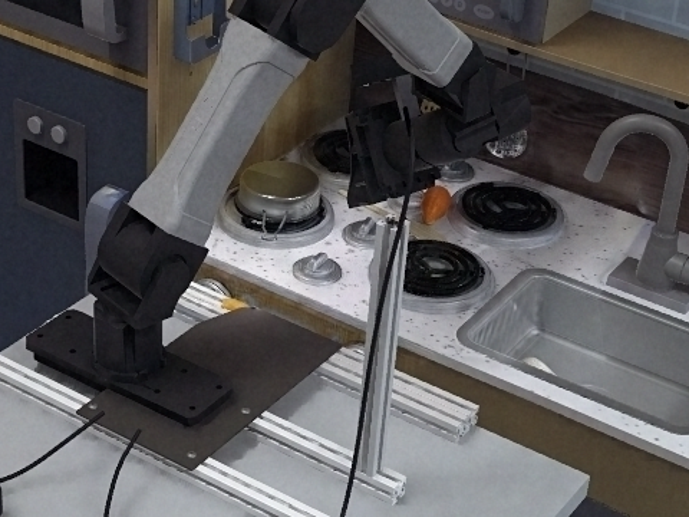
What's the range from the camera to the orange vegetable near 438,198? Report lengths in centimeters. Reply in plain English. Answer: Looking through the camera, the orange vegetable near 438,198 is about 187 centimeters away.
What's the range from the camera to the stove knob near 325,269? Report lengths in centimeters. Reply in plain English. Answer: Looking through the camera, the stove knob near 325,269 is about 176 centimeters away.
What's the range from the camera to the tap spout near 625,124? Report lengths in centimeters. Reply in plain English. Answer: Looking through the camera, the tap spout near 625,124 is about 170 centimeters away.
